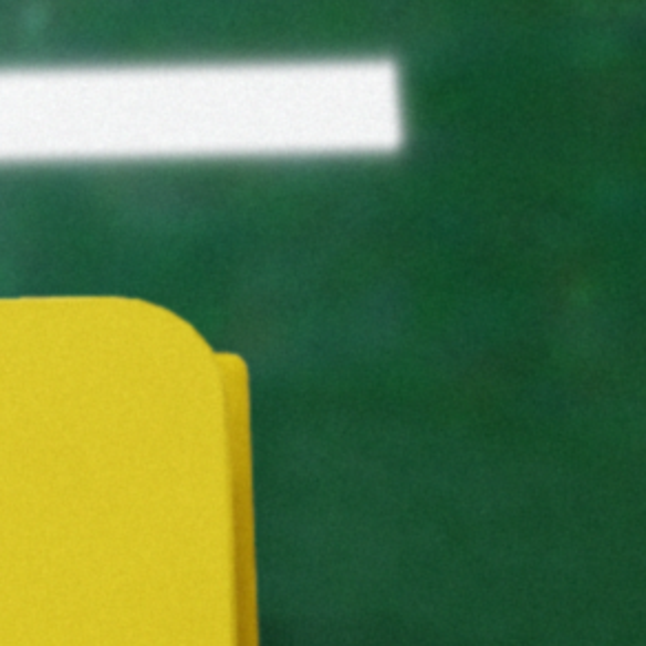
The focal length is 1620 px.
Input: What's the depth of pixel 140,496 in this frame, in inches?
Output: 4.2 in
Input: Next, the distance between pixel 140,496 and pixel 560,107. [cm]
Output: 11.1 cm
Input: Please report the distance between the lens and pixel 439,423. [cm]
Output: 18.4 cm
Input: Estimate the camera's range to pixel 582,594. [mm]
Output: 177 mm
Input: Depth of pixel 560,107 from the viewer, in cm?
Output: 20.2 cm
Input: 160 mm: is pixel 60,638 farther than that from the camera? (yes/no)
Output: No
